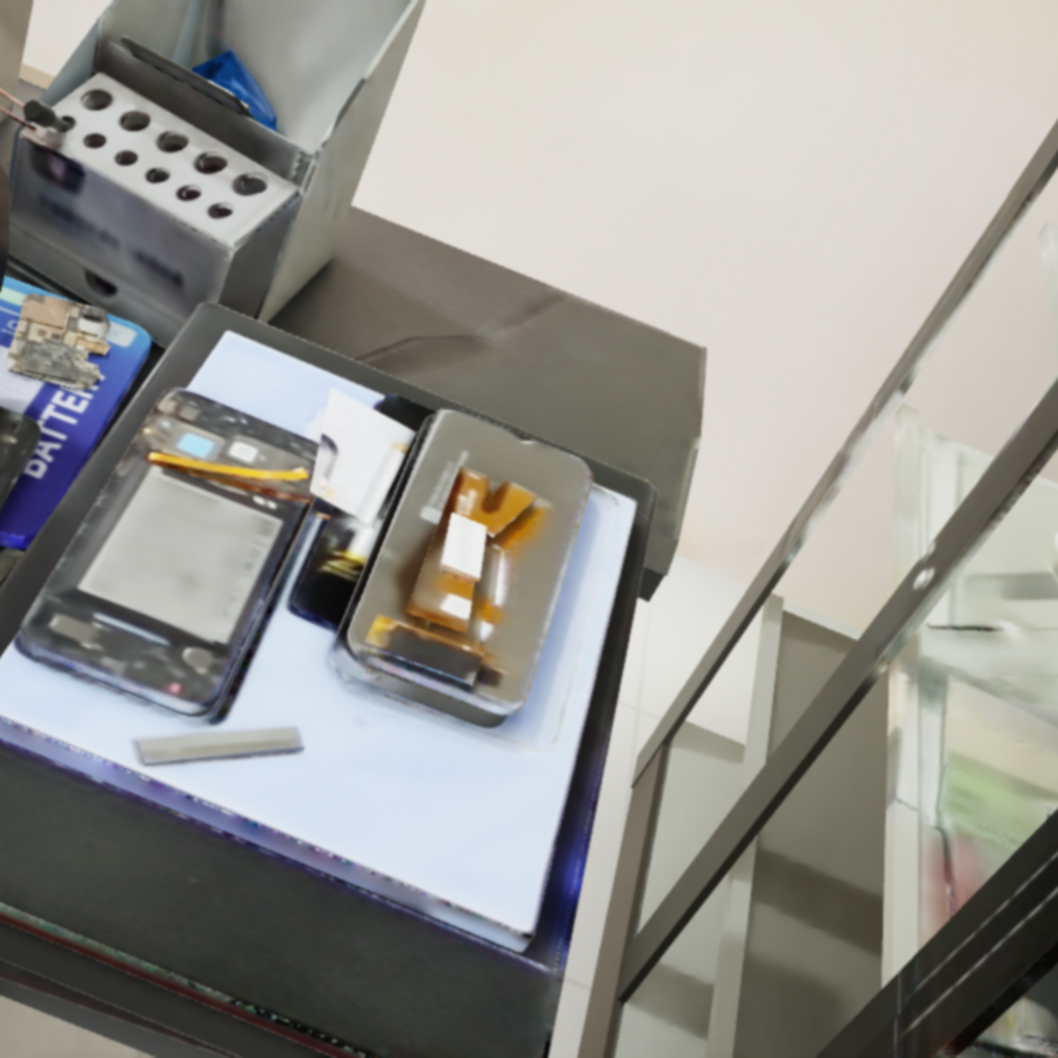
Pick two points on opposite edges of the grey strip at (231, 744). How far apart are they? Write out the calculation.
Actual size ~ 5.7 cm
Edge pixels: (140, 753), (301, 738)
Size in the image = sqrt((301 - 140)**2 + (753 - 738)**2) = 162 px
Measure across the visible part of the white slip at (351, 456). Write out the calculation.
Actual size ~ 3.6 cm
Edge pixels: (319, 441), (395, 477)
Size in the image = sqrt((395 - 319)**2 + (477 - 441)**2) = 84 px
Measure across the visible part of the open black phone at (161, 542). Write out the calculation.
Actual size ~ 7.5 cm
Edge pixels: (90, 508), (269, 593)
Size in the image = sqrt((269 - 90)**2 + (593 - 508)**2) = 198 px
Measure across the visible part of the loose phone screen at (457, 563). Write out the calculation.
Actual size ~ 7.6 cm
Edge pixels: (378, 531), (556, 604)
Size in the image = sqrt((556 - 378)**2 + (604 - 531)**2) = 192 px
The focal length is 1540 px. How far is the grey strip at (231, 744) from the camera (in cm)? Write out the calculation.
Distance = focal length * actual size / size in the image = 1540 * 5.7 / 162 = 54.2 cm
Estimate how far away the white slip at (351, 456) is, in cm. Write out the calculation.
Distance = focal length * actual size / size in the image = 1540 * 3.6 / 84 = 66.0 cm
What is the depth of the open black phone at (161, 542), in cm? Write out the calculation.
Distance = focal length * actual size / size in the image = 1540 * 7.5 / 198 = 58.3 cm
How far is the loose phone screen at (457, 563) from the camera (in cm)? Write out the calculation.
Distance = focal length * actual size / size in the image = 1540 * 7.6 / 192 = 61.0 cm
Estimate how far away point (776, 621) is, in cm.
153.0
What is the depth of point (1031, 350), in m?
1.765
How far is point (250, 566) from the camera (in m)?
0.581
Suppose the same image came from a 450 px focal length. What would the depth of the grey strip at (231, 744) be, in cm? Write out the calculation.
Distance = focal length * actual size / size in the image = 450 * 5.7 / 162 = 15.8 cm
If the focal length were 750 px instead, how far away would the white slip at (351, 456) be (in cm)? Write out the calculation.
Distance = focal length * actual size / size in the image = 750 * 3.6 / 84 = 32.1 cm
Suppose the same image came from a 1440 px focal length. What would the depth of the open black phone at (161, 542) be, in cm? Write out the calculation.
Distance = focal length * actual size / size in the image = 1440 * 7.5 / 198 = 54.5 cm
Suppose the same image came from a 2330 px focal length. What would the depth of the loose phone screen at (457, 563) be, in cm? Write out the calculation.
Distance = focal length * actual size / size in the image = 2330 * 7.6 / 192 = 92.2 cm
